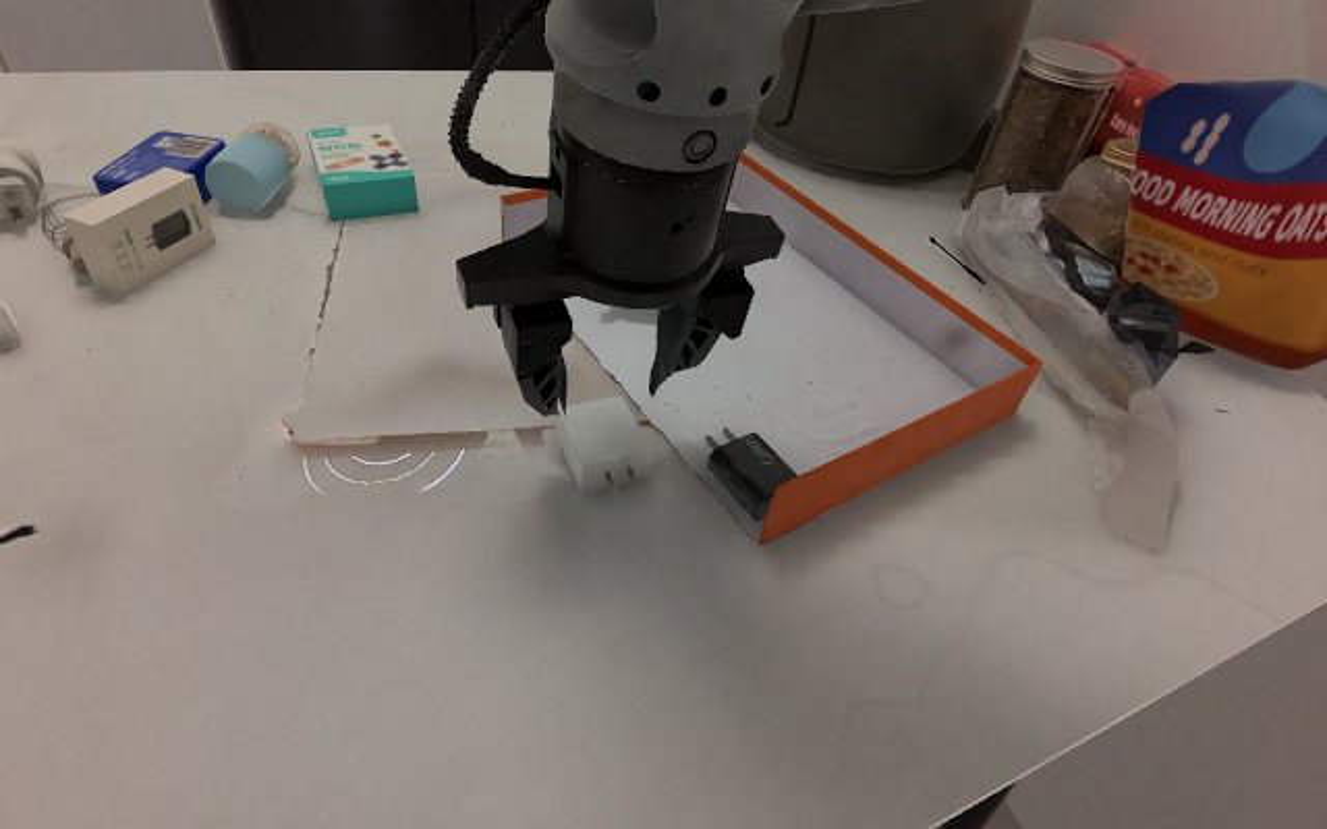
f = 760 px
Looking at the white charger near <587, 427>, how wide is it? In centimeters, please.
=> 4.4 centimeters, roughly.
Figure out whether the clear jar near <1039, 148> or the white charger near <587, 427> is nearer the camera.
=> Going with the white charger.
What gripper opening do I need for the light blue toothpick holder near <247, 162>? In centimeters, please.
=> About 5.7 centimeters across.
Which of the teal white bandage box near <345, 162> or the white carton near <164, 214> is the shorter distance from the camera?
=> It looks like the white carton is nearer.
